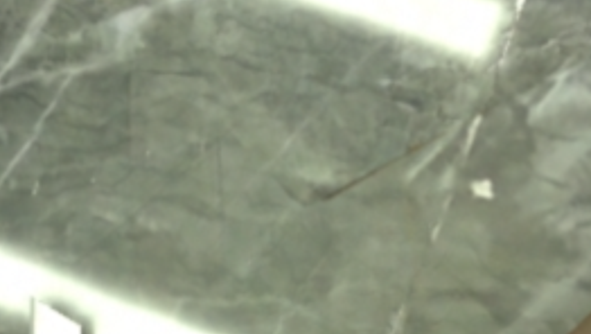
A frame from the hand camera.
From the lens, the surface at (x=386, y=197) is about 0.329 m away.
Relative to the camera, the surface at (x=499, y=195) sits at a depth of 0.321 m.
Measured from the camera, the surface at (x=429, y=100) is 0.326 m away.
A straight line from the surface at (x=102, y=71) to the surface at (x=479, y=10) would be 0.120 m long.
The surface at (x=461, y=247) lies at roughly 0.323 m from the camera.
